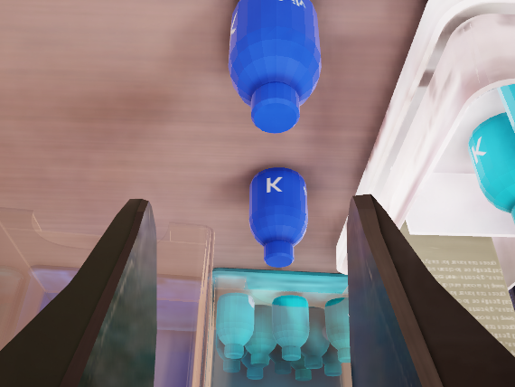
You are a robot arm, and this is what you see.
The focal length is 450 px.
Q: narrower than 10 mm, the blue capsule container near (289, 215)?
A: nope
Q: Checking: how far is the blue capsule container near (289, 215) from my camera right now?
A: around 190 mm
